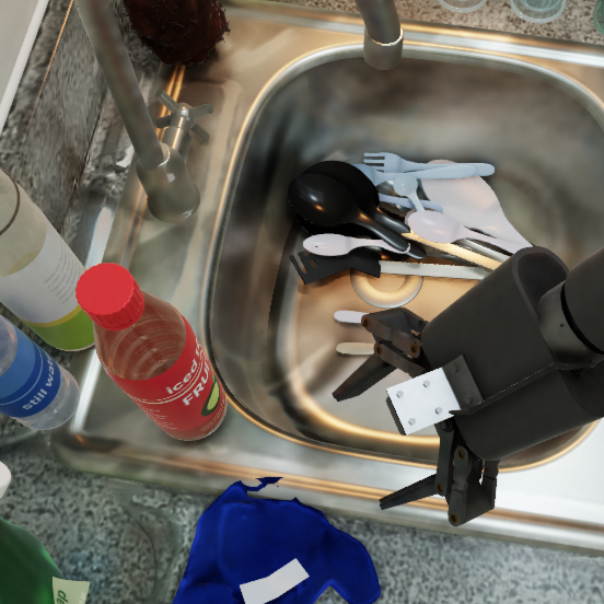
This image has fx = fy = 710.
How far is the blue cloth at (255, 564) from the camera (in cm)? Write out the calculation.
Physical span ≈ 13.8 cm
Opposite edges: (171, 603), (335, 528)
Apparent span = √((335 - 171)² + (603 - 528)²) = 180 px
Distance from the camera = focal length · physical span / apparent span = 710 · 13.8 / 180 = 54.4 cm
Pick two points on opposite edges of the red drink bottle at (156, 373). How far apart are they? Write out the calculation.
Physical span ≈ 5.8 cm
Opposite edges: (127, 394), (200, 344)
Apparent span = √((200 - 127)² + (394 - 344)²) = 88 px
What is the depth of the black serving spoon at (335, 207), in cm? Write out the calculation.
Physical span ≈ 15.4 cm
Opposite edges: (289, 184), (409, 244)
Apparent span = √((409 - 289)² + (244 - 184)²) = 134 px
Distance from the camera = focal length · physical span / apparent span = 710 · 15.4 / 134 = 81.6 cm
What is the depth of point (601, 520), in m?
0.579
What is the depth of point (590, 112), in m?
0.708
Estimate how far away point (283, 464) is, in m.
0.589
